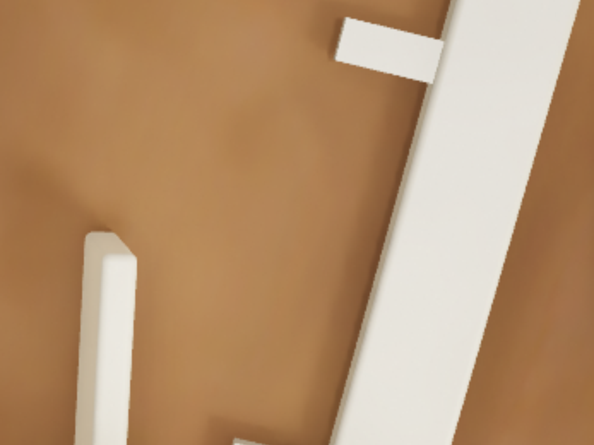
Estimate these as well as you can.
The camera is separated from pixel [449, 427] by 13.5 cm.
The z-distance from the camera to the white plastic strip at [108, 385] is 12.2 cm.
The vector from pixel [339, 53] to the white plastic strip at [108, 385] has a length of 3.9 cm.
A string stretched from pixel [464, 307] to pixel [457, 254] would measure 0.5 cm.
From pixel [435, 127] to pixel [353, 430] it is 3.1 cm.
